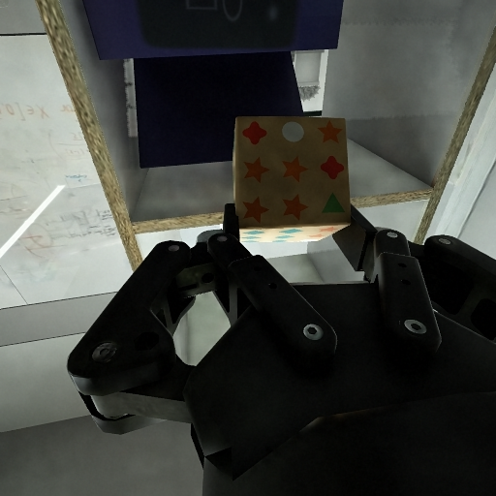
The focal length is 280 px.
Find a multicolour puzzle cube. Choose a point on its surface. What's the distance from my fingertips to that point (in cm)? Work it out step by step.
Where the fingertips would meet: pixel (285, 214), depth ≈ 16.2 cm
Multicolour puzzle cube: pixel (281, 162), depth ≈ 13.9 cm
Ahead = object depth − fingertip depth = 13.9 − 16.2 = -2.3 cm
Right of the fingertips ≈ -0.5 cm
Down from the fingertips ≈ -2.3 cm
Straight-line distance = √(ahead² + right² + down²) = √((-2.3)² + (-0.5)² + (-2.3)²) = 3.3 cm
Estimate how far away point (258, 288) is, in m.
0.080
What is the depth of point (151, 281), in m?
0.088
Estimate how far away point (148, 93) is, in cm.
29.8
